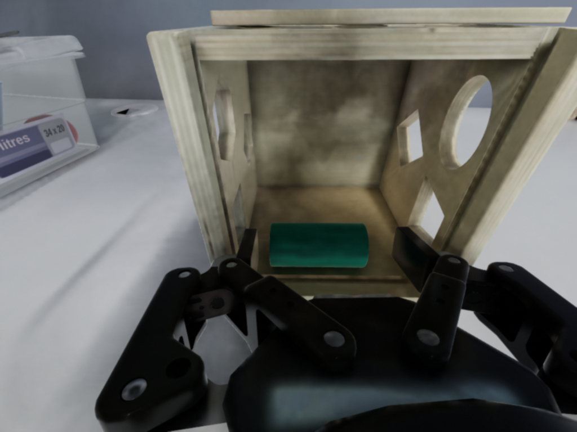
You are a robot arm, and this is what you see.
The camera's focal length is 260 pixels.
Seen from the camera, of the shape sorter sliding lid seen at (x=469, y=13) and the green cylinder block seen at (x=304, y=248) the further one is the green cylinder block.
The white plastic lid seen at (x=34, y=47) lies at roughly 261 mm from the camera.
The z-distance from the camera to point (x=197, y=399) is 65 mm.
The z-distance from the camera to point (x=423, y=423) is 34 mm.
